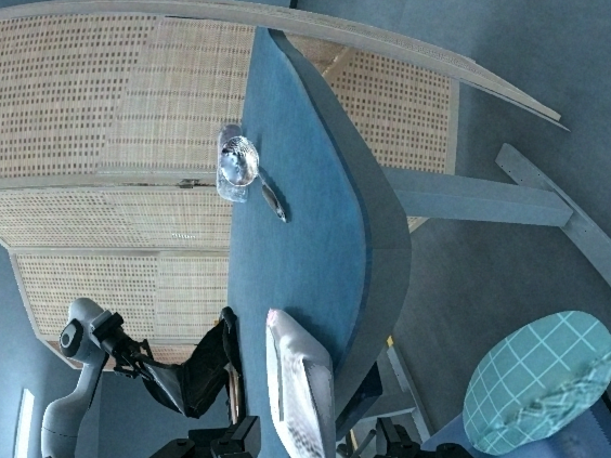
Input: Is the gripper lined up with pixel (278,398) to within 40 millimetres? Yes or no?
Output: yes
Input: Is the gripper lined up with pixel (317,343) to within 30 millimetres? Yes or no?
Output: no
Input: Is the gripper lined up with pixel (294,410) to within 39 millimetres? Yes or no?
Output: yes
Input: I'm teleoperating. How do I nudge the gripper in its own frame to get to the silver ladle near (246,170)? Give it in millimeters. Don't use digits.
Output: one hundred twenty millimetres to the left, two hundred fifty-one millimetres up, three hundred thirteen millimetres forward
